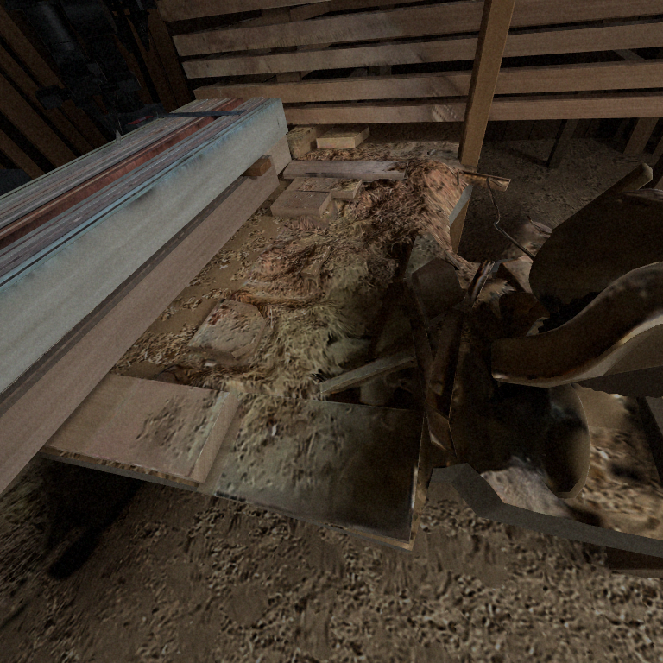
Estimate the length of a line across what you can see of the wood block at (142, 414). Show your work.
Physical size ≈ 13.4 cm
Edge pixels: (131, 465), (151, 380)
Size in pixels = √((151 − 131)² + (465 − 380)²) = 87 px
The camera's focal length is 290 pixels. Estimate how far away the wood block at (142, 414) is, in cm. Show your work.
Distance from the camera = focal length × physical size ÷ size in pixels = 290 × 13.4 ÷ 87 = 44.7 cm
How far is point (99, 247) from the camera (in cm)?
45.7
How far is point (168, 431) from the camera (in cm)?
41.7
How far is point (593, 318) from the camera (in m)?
0.24
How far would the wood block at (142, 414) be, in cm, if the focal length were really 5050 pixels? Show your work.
Distance from the camera = focal length × physical size ÷ size in pixels = 5050 × 13.4 ÷ 87 = 777.8 cm
